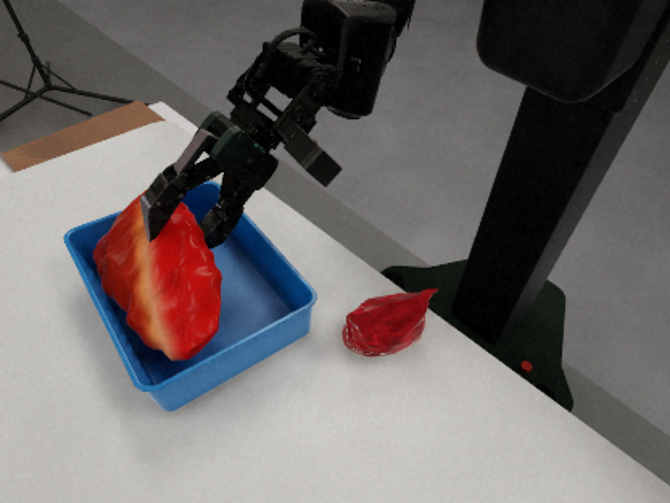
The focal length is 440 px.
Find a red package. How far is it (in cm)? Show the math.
Position in the image: (158, 299)
Endpoints: (121, 307), (207, 246)
Size in pixels = √((207 − 121)² + (307 − 246)²) = 105 px
Actual size ≈ 12.5 cm
Distance from the camera = focal length × actual size / size in pixels = 440 × 12.5 / 105 = 52.4 cm
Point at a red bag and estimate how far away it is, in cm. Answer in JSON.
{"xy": [380, 315], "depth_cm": 49.3}
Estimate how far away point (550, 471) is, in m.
0.473
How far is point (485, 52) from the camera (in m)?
0.572
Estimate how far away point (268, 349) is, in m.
0.527
